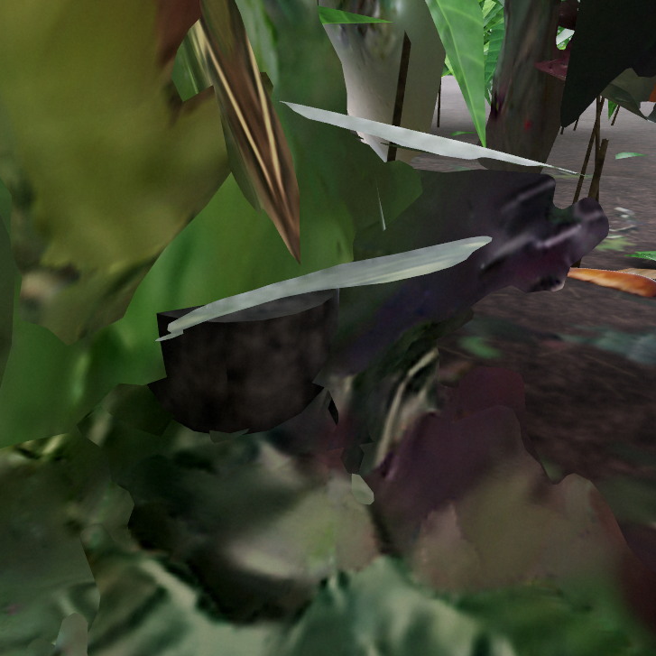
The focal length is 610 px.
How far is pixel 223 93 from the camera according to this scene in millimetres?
120

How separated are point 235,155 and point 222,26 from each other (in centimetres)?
3.5

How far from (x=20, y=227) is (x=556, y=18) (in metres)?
0.580

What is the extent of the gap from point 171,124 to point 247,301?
2.48 inches

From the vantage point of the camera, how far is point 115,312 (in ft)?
0.614

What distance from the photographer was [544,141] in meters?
0.684

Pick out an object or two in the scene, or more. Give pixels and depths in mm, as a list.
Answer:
- orange-brown elongated leaf [606, 280]: 604 mm

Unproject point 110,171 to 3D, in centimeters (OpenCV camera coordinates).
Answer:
(-4.8, -3.4, 13.5)

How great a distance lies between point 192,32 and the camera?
12.0 cm

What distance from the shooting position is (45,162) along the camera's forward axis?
127 mm

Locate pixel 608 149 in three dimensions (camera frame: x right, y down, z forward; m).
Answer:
(0.734, -0.467, 1.616)

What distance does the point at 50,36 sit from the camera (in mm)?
104

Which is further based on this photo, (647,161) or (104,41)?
(647,161)

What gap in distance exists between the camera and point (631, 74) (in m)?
0.576

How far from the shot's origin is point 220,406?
23.5cm

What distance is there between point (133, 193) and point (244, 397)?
4.30 inches

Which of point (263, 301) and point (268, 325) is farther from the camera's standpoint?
point (268, 325)
